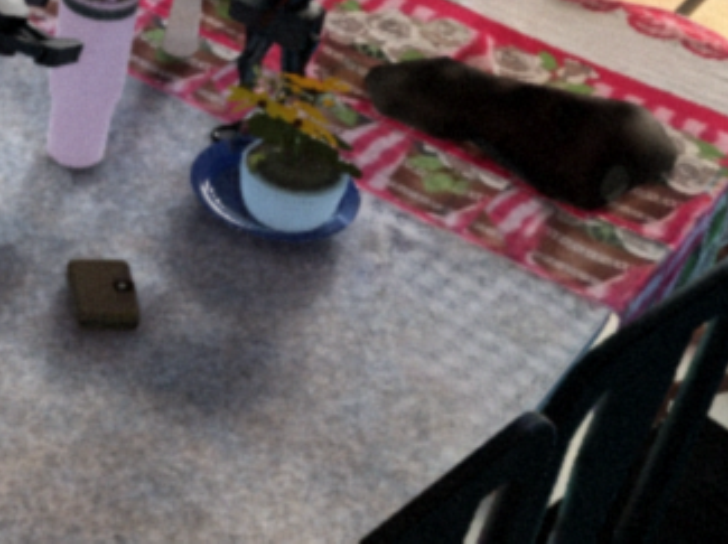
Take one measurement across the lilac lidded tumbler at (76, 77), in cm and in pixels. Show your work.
Real size ≈ 8.5 cm
Opposite edges: (49, 73), (122, 84)
Size in pixels = √((122 - 49)² + (84 - 73)²) = 74 px
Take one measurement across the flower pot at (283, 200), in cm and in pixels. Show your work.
Real size ≈ 11.9 cm
Opposite edges: (241, 154), (341, 138)
Size in pixels = √((341 - 241)² + (154 - 138)²) = 101 px
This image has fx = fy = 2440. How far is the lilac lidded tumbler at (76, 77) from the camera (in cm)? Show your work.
Distance from the camera = focal length × real size / size in pixels = 2440 × 8.5 / 74 = 280.3 cm
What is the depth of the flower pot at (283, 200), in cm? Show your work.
Distance from the camera = focal length × real size / size in pixels = 2440 × 11.9 / 101 = 287.5 cm
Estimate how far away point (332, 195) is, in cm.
276.0
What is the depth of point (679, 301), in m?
2.240
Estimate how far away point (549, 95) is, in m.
3.114
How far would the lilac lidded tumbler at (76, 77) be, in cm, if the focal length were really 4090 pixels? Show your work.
Distance from the camera = focal length × real size / size in pixels = 4090 × 8.5 / 74 = 469.8 cm
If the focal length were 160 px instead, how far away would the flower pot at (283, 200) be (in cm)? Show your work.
Distance from the camera = focal length × real size / size in pixels = 160 × 11.9 / 101 = 18.9 cm
